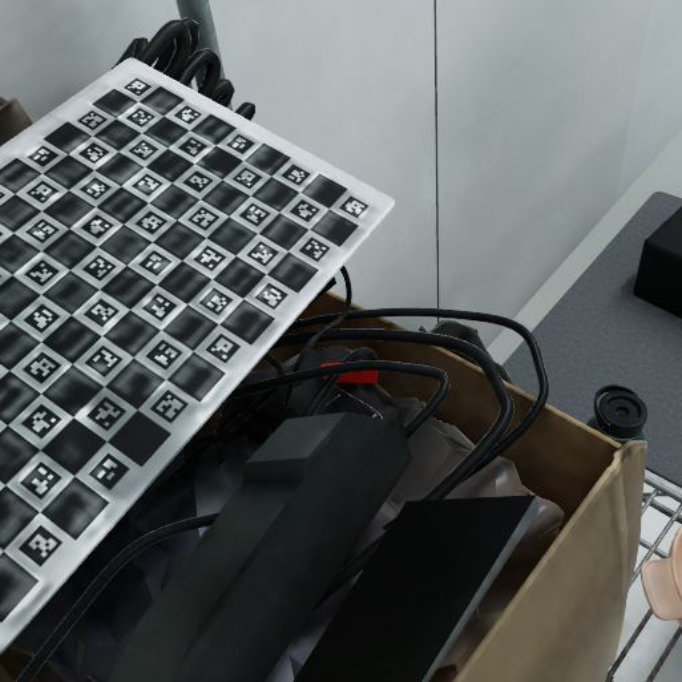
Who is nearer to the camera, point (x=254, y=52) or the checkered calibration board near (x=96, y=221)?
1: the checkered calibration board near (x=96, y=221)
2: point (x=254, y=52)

1

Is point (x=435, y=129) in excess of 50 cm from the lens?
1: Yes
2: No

1

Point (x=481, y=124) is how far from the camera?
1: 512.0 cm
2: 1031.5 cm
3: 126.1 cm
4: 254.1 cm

3

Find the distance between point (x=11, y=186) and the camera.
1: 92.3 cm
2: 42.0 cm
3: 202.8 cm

2

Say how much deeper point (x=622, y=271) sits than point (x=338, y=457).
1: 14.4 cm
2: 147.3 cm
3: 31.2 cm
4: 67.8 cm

2

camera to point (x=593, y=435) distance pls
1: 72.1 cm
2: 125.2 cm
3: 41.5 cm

3

